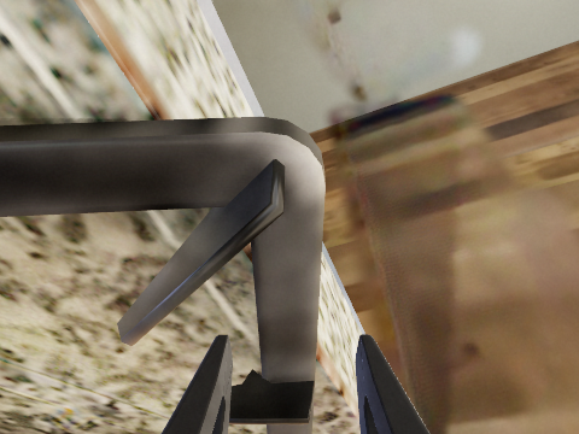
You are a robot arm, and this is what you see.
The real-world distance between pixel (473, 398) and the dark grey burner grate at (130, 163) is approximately 479 mm.
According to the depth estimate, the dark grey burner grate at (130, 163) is 82 mm from the camera.
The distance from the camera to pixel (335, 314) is 199 mm.
